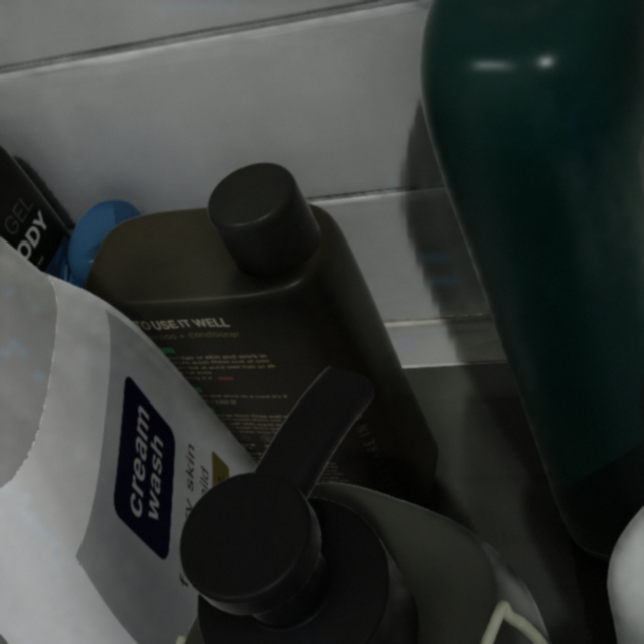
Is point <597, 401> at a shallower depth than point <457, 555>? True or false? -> False.
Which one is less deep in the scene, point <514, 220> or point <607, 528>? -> point <514, 220>
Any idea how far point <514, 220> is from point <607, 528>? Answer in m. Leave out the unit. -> 0.152
